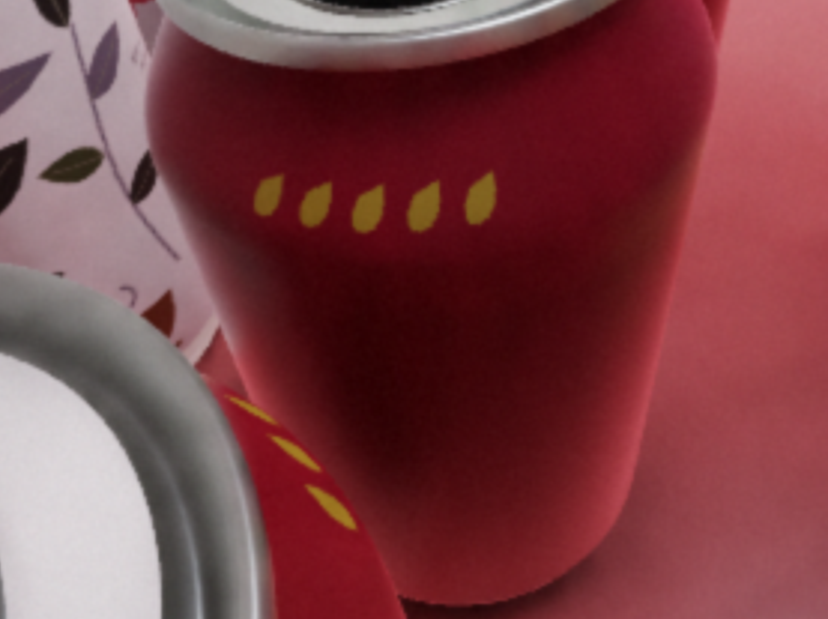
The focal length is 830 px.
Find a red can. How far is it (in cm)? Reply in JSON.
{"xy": [411, 88], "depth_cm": 7.2}
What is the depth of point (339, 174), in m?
0.077
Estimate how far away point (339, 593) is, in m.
0.050
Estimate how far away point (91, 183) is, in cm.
14.3
